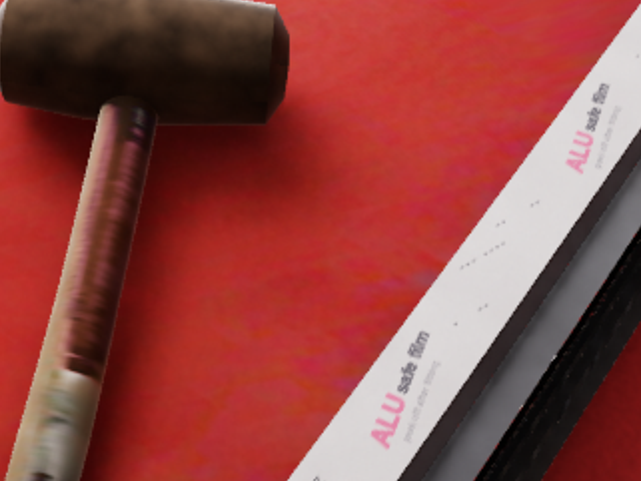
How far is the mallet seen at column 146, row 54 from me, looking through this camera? About 56.5 centimeters.
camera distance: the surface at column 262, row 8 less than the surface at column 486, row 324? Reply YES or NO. NO.
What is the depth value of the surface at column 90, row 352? About 52.2 centimeters.
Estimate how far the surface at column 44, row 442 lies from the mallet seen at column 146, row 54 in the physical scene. About 16.5 centimeters.
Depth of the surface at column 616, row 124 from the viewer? About 55.4 centimeters.
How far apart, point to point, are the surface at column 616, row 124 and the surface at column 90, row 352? About 22.4 centimeters.
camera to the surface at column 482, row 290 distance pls About 51.0 centimeters.
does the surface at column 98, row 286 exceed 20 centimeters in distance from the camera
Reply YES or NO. YES.
